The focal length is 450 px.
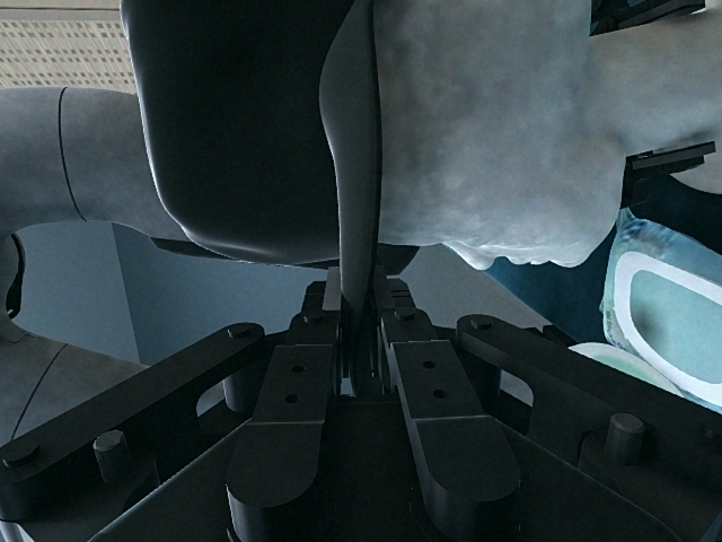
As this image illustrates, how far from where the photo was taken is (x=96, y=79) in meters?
1.021

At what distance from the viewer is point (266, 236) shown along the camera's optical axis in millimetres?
202

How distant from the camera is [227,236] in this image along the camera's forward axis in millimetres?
206

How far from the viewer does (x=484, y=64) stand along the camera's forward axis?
0.188 meters

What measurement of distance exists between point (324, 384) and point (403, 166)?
0.149 m

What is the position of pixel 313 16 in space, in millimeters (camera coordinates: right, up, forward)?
(-17, 90, 158)

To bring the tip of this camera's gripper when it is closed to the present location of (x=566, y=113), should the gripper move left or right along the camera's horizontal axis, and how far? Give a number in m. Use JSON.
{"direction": "right", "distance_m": 0.102}

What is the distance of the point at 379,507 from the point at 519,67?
0.187 meters

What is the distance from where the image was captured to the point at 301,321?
114 mm

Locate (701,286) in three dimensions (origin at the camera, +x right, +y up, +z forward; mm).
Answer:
(208, -9, 281)

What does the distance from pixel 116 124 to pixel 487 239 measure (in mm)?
290

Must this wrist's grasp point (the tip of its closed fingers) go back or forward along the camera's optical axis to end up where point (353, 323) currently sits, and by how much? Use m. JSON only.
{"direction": "back", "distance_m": 0.031}

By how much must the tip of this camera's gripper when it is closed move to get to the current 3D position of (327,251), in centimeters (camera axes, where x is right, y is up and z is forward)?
(-1.5, 2.0, 6.9)

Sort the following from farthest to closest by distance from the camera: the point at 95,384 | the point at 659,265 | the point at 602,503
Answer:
the point at 95,384, the point at 659,265, the point at 602,503

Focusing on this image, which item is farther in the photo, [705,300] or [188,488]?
[705,300]

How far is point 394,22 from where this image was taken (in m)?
0.191

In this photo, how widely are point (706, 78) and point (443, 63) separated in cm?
15.9

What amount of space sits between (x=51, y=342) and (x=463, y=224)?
36.1 centimetres

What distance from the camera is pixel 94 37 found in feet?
3.016

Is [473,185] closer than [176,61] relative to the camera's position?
No

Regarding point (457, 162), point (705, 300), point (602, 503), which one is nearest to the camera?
point (602, 503)

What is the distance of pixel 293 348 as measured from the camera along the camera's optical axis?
92mm

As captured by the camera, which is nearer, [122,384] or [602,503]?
[602,503]

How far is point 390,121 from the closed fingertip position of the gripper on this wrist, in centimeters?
9.2

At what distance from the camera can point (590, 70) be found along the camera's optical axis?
0.233 meters

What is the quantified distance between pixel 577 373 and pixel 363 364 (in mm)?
79

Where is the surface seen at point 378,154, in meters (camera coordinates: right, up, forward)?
(0.005, 0.031, 0.121)
